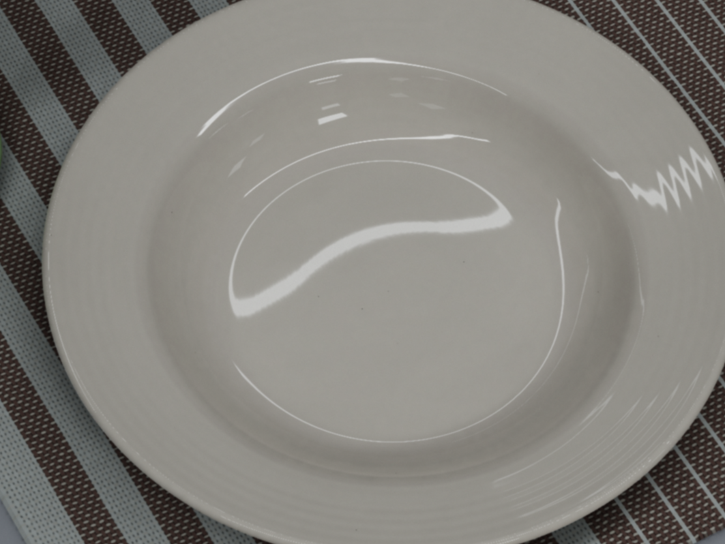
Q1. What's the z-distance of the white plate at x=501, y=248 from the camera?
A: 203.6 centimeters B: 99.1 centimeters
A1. B

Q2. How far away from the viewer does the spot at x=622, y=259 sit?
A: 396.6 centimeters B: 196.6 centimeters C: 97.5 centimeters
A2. C

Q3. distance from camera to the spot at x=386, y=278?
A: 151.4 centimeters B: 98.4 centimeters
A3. B

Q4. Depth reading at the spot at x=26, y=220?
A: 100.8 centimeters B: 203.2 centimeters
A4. A

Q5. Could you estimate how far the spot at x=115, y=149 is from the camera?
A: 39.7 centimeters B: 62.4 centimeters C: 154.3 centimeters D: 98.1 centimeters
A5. D

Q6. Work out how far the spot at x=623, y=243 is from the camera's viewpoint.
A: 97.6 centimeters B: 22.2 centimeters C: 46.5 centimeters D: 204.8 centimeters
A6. A

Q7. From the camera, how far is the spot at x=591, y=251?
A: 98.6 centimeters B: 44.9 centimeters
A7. A

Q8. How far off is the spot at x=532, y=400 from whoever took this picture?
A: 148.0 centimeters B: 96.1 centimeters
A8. B

